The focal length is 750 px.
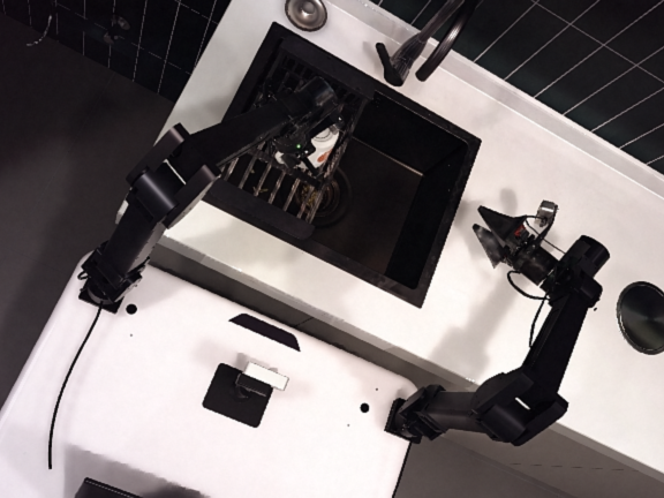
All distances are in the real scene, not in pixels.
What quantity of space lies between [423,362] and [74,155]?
1234mm

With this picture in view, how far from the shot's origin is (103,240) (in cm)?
213.1

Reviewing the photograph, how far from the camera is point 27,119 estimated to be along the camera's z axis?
2.143 metres

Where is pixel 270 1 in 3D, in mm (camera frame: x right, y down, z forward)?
(-123, -496, 1521)

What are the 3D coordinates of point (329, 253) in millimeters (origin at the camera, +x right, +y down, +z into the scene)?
(-5, 8, 1433)

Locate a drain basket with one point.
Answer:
[315,62]

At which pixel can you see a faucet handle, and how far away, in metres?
[395,77], 1.475 metres

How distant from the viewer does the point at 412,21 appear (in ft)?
5.042

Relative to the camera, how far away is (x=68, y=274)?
2082mm

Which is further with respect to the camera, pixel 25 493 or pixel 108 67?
pixel 108 67

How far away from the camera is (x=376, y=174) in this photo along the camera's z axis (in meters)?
1.748

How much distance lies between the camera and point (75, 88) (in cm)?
220.5

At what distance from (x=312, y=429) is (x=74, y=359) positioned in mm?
437

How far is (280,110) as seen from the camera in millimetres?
1123

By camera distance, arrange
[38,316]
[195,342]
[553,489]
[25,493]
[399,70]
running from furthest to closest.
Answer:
1. [553,489]
2. [38,316]
3. [399,70]
4. [195,342]
5. [25,493]

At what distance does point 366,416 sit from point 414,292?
0.256 m

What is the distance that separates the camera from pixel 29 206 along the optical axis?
6.861ft

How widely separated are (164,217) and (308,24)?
0.684 metres

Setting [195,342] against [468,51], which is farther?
[468,51]
